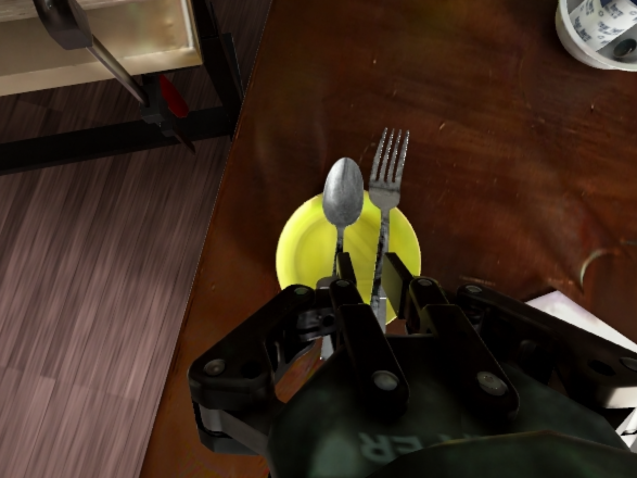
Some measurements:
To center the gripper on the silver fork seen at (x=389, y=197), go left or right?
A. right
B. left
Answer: A. right
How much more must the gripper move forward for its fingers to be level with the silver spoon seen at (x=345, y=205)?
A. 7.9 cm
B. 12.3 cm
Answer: A. 7.9 cm
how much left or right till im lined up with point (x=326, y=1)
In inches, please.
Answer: 0.7 in to the left.
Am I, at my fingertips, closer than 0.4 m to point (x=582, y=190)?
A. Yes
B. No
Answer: A. Yes
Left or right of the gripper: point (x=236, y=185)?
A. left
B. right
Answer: A. left
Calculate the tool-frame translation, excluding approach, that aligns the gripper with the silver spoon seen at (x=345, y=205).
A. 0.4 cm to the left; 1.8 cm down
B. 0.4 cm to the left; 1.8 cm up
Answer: B. 0.4 cm to the left; 1.8 cm up
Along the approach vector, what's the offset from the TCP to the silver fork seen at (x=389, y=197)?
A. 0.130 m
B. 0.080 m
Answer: B. 0.080 m
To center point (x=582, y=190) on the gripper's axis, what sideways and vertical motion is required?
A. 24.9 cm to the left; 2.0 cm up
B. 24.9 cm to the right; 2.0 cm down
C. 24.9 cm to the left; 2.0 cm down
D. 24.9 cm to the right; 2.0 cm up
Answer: D. 24.9 cm to the right; 2.0 cm up
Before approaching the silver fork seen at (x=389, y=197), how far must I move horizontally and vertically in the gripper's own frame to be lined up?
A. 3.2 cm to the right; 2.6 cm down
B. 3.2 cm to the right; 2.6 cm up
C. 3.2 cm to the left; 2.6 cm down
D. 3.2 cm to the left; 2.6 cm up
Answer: B. 3.2 cm to the right; 2.6 cm up
